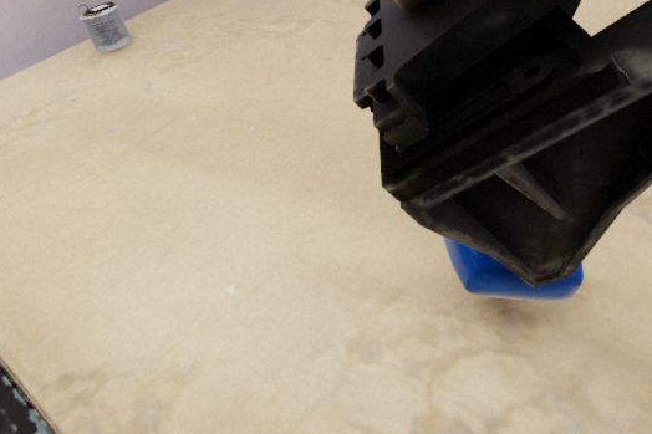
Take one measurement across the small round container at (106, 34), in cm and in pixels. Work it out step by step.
Actual size ≈ 5.5 cm
Opposite edges: (90, 40), (126, 28)
Size in the image = √((126 - 90)² + (40 - 28)²) = 38 px
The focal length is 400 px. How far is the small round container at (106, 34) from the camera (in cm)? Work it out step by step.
Depth = focal length · actual size / size in the image = 400 · 5.5 / 38 = 57.9 cm
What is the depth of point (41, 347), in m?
0.221
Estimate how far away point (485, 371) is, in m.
0.169
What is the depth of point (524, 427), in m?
0.152
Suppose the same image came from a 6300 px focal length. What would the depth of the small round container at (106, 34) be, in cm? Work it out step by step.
Depth = focal length · actual size / size in the image = 6300 · 5.5 / 38 = 911.8 cm
